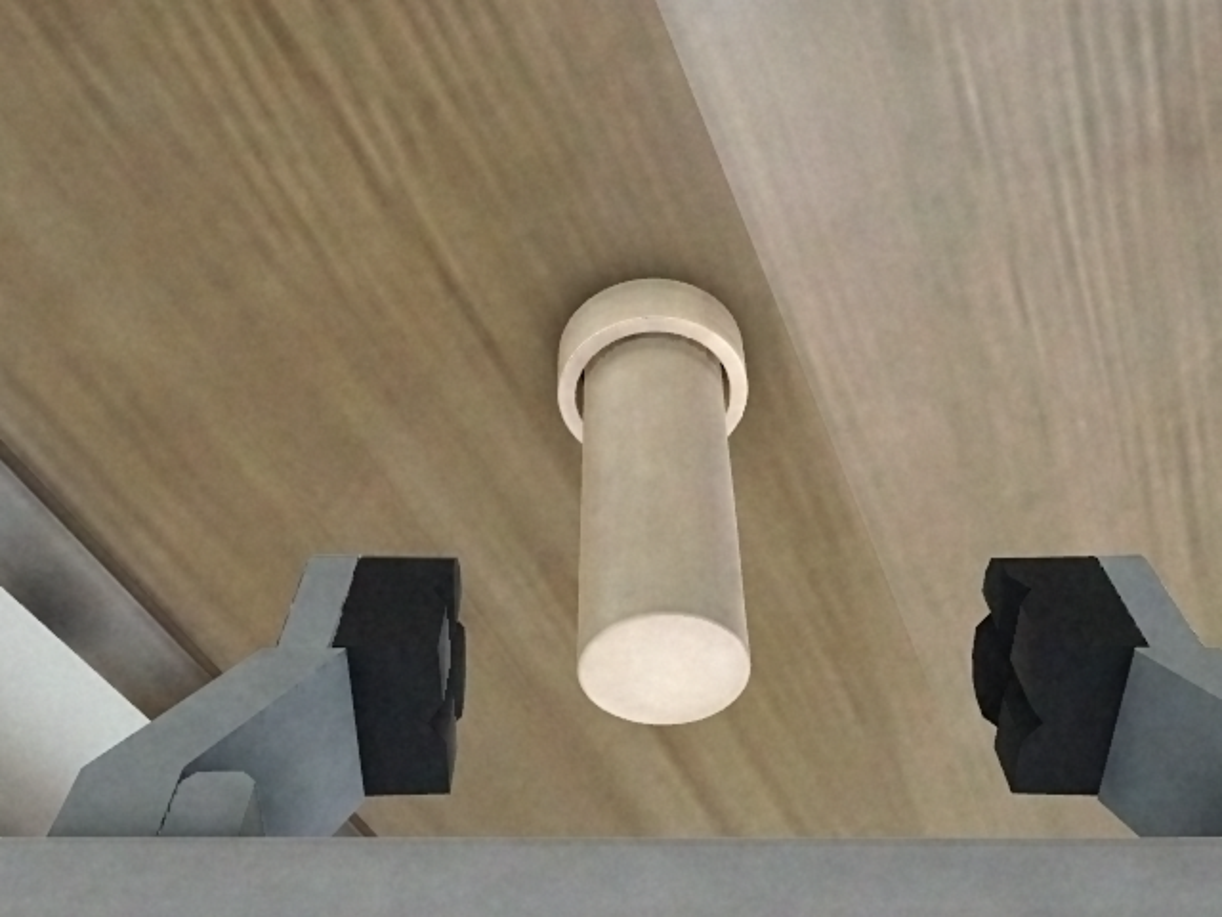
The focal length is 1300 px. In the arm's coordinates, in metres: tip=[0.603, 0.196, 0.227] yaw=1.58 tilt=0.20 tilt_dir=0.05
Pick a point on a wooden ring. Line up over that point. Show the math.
Wooden ring: pixel (619, 300)
Where the gripper would land: (667, 47)
Error right in the image ≈ -0.008 m
Error up in the image ≈ -0.051 m
Image right, in the arm's axes = (cos(yaw), sin(yaw)) = (cos(1.58), sin(1.58)) = (-0.009, 1.000)
Image up, in the arm's axes = (-sin(yaw), cos(yaw)) = (-1.000, -0.009)
Move = error right × image right + error up × image up = -0.008 × (-0.009, 1.000) + (-0.051) × (-1.000, -0.009) = (0.051, -0.008) m
New position = tip + move = (0.603, 0.196) + (0.051, -0.008) = (0.654, 0.188) m
Distance to move = √(0.051² + (-0.008)²) = 0.052 m
Lined up already (within 0.02 m)? 0.052 ≥ 0.02, so no
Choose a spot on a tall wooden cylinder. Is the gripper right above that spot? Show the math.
Tall wooden cylinder: pixel (631, 644)
Where the gripper would land: (667, 47)
Error right in the image ≈ -0.008 m
Error up in the image ≈ -0.063 m
Image right, in the arm's axes = (cos(yaw), sin(yaw)) = (cos(1.58), sin(1.58)) = (-0.009, 1.000)
Image up, in the arm's axes = (-sin(yaw), cos(yaw)) = (-1.000, -0.009)
Move = error right × image right + error up × image up = -0.008 × (-0.009, 1.000) + (-0.063) × (-1.000, -0.009) = (0.063, -0.007) m
New position = tip + move = (0.603, 0.196) + (0.063, -0.007) = (0.666, 0.189) m
Distance to move = √(0.063² + (-0.007)²) = 0.063 m
Lined up (within 0.02 m)? 0.063 ≥ 0.02, so no
